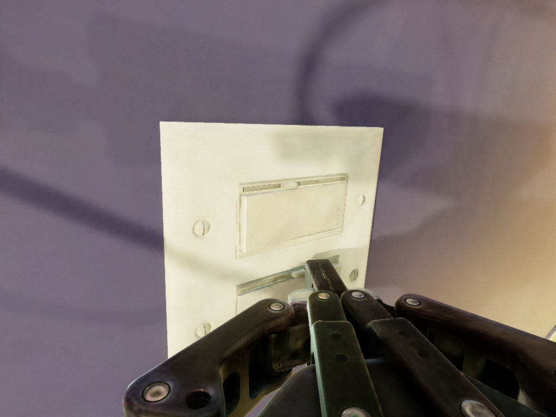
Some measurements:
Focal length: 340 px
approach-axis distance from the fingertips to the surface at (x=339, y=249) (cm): 2
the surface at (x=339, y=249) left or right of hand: right
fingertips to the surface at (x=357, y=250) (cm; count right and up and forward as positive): +3, +0, +3
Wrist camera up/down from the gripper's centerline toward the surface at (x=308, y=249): up
